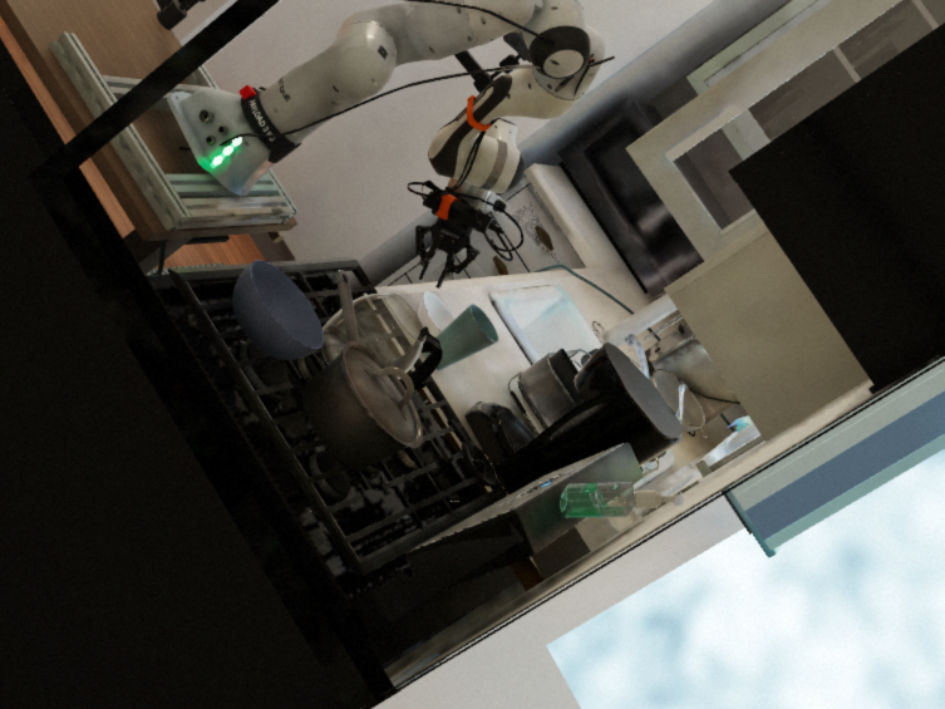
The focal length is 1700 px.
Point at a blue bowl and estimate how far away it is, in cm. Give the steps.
Location: (254, 304)
Opposite edges: (238, 278), (312, 352)
Span in the image = sqrt((312 - 238)^2 + (352 - 278)^2) = 105 px
Physical span ≈ 16.0 cm
Depth = focal length * physical span / span in the image = 1700 * 16.0 / 105 = 259.0 cm
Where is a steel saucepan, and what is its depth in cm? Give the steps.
Location: (354, 438)
Opposite edges: (316, 375), (376, 463)
Span in the image = sqrt((376 - 316)^2 + (463 - 375)^2) = 107 px
Physical span ≈ 16.3 cm
Depth = focal length * physical span / span in the image = 1700 * 16.3 / 107 = 259.0 cm
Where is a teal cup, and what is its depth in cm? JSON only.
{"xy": [472, 325], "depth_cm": 325.4}
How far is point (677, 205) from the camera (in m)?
3.341
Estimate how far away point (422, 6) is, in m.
2.862
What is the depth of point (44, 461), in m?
2.533
